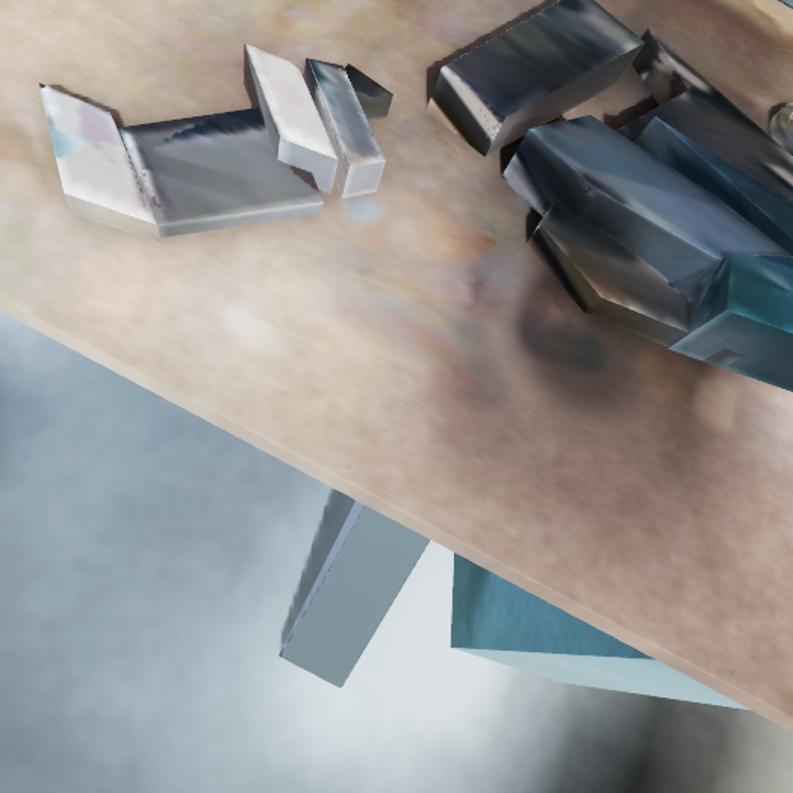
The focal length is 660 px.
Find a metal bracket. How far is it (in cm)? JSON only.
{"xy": [300, 115], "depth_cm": 27.4}
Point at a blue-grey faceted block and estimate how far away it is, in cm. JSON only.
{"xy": [554, 167], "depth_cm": 28.7}
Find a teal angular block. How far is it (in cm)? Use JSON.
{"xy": [783, 327], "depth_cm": 26.6}
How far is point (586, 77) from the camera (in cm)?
31.5
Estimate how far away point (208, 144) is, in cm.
27.7
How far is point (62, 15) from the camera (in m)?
0.296
